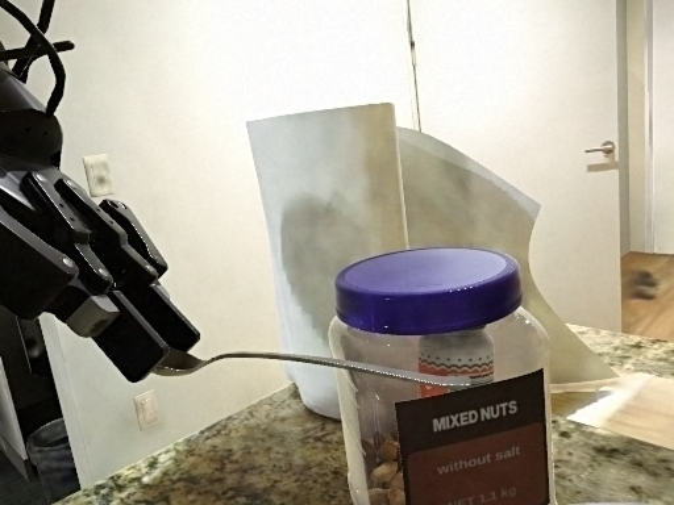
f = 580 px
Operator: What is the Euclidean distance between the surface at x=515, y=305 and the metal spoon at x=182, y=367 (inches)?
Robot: 7.2
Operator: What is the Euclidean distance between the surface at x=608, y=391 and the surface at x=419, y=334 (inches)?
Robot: 19.8
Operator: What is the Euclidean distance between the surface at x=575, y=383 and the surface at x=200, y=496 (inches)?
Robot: 19.6
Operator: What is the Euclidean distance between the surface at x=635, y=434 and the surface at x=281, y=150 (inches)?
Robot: 18.6
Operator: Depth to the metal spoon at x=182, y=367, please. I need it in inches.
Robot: 10.8
